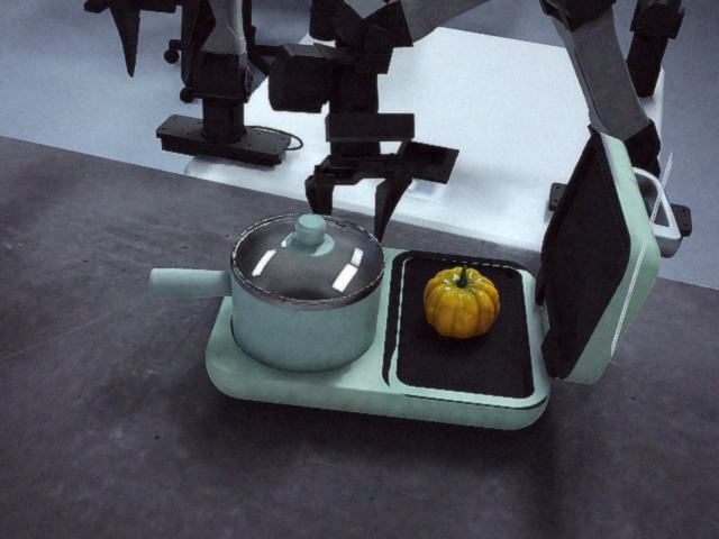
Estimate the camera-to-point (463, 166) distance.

136.6 cm

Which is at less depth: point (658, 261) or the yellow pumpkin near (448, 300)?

Point (658, 261)

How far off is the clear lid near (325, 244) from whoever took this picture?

88.4 cm

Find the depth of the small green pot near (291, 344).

86.8 cm

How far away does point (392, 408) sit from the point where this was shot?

88.3 cm

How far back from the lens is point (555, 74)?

165.5 cm

